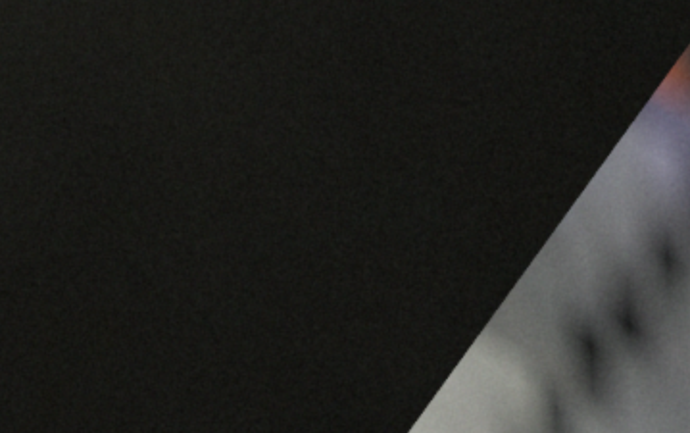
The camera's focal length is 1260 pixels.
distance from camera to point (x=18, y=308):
1.18 m
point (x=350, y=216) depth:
1.31 m
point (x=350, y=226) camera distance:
1.31 m
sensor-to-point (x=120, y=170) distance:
1.20 m
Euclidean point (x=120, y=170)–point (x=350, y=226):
0.25 m
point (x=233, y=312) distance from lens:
1.27 m
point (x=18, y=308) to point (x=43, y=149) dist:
0.15 m
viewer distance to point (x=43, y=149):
1.17 m
